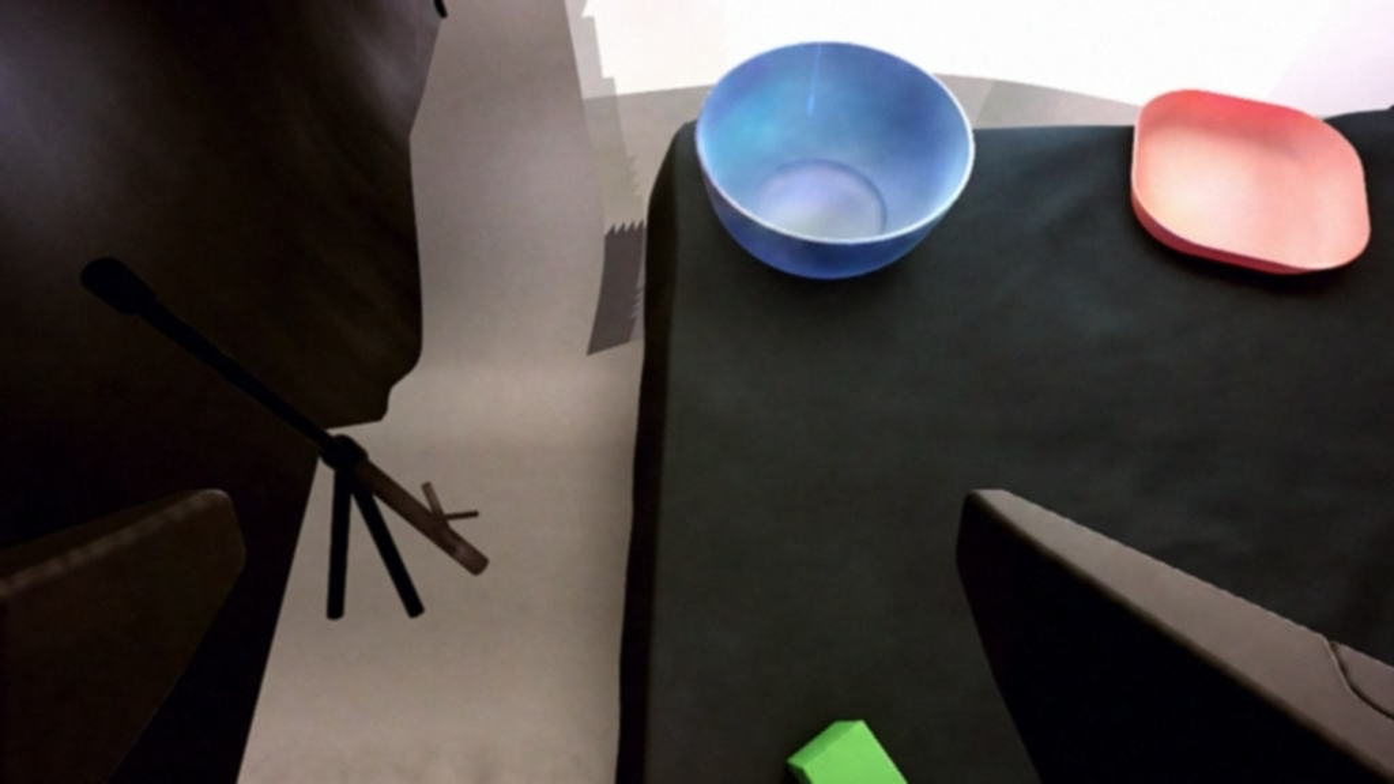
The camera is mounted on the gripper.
Prompt: How about the blue bowl, does it exceed 8 cm across? Write 1 for yes and 0 for no.
Response: 1

Prompt: How far off is the blue bowl from whoever took this picture? No need to be exact. Tell me briefly.
Response: About 44 cm.

Prompt: What distance separates the blue bowl seen at (832,165) from the pink dish seen at (1251,215)? No need to be exact. Tell me briefly.
Response: Around 26 cm, point to point.

